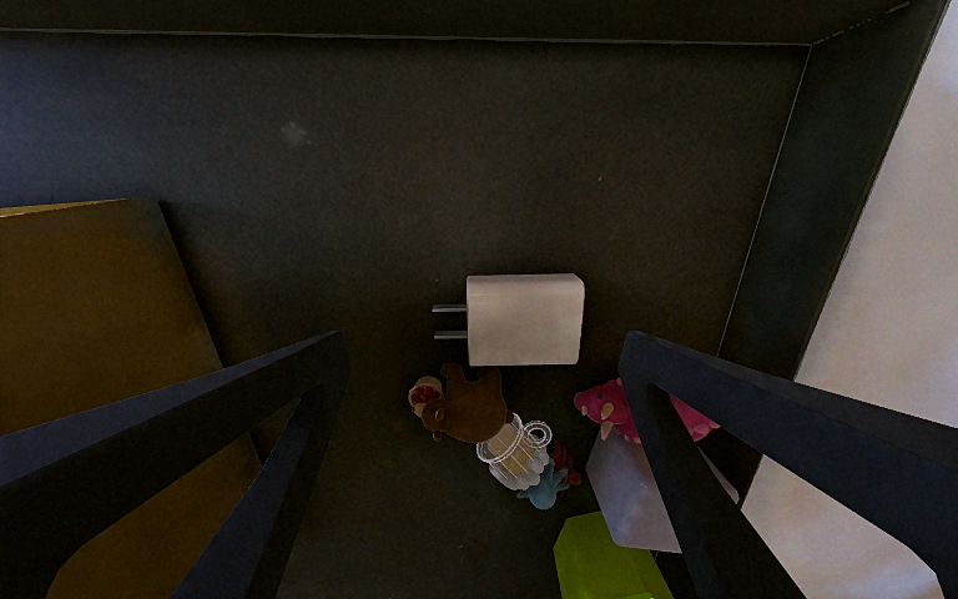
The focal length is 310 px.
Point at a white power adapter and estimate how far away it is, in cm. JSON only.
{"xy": [543, 331], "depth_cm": 11.9}
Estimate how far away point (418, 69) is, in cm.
10.6
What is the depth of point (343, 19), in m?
0.093
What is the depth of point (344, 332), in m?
0.138
